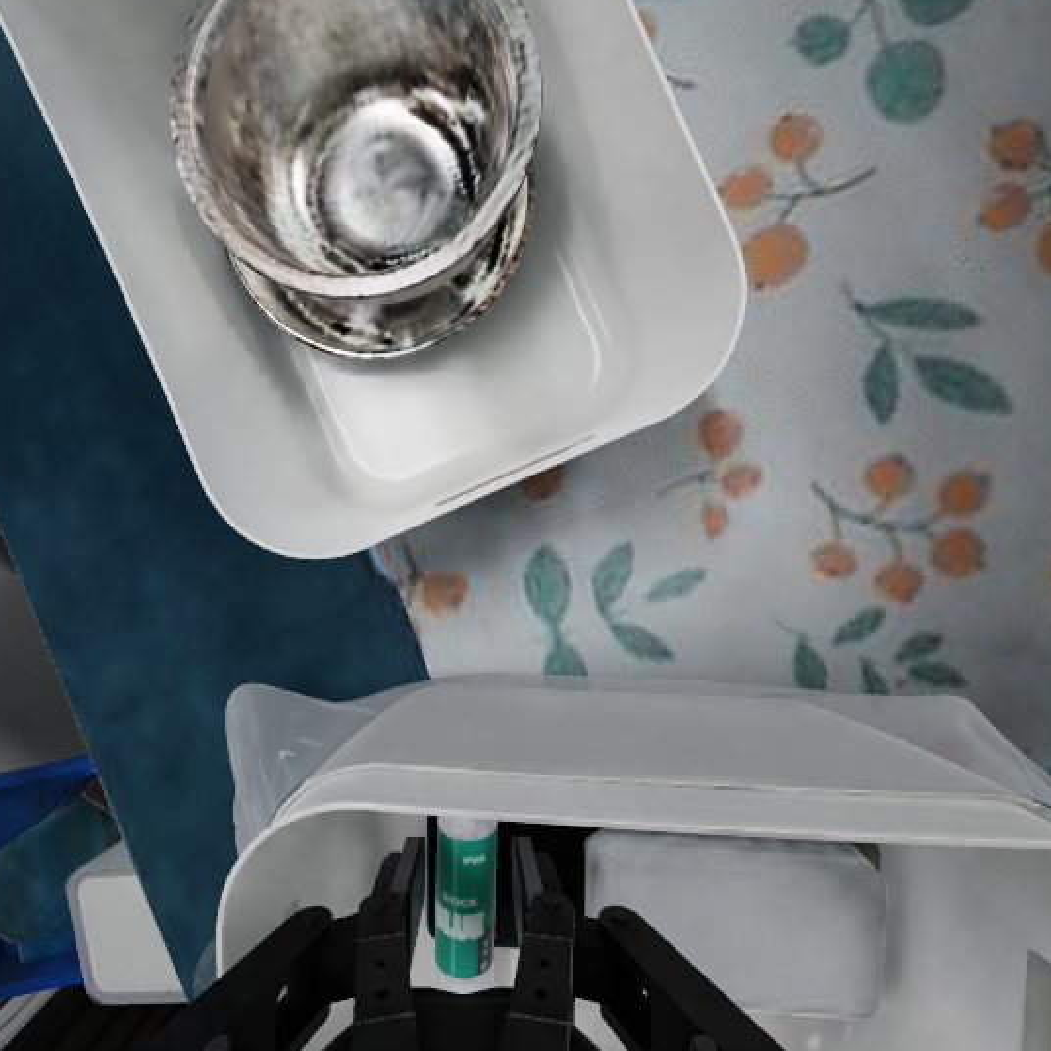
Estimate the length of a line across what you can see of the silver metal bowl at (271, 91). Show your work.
Actual size ≈ 12.8 cm
Edges: (172, 140), (536, 140)
Size in the image = 536 - 172 = 364 px
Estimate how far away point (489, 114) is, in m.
0.204
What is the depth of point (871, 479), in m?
0.228
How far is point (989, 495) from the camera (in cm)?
22.4
